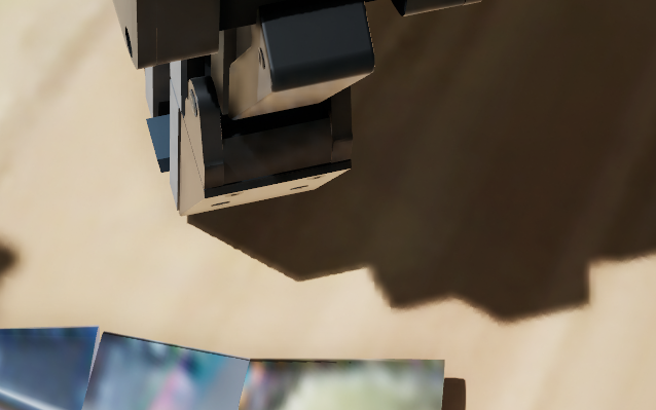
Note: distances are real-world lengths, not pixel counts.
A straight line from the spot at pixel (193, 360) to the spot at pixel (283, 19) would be 3.7 inches long.
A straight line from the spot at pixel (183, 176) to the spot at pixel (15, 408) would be 2.0 inches long.
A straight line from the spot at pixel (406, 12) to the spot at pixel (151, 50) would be 1.5 inches long.
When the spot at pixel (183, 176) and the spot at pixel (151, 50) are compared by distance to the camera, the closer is the spot at pixel (151, 50).
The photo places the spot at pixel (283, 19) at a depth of 14.6 inches.
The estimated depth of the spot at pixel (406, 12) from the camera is 14.9 inches.
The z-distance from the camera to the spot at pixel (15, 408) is 17.5 inches.
